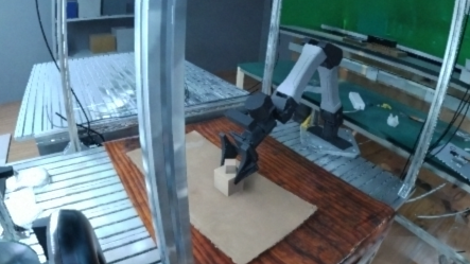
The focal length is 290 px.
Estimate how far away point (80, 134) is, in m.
0.862
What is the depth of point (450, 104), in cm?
146.9
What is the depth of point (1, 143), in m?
0.798
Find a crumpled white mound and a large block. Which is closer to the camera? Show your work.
Crumpled white mound: at (34, 179), depth: about 63.8 cm
Large block: at (228, 183), depth: about 74.1 cm
Compare the depths: 63.8 < 74.1
Closer to the camera: crumpled white mound
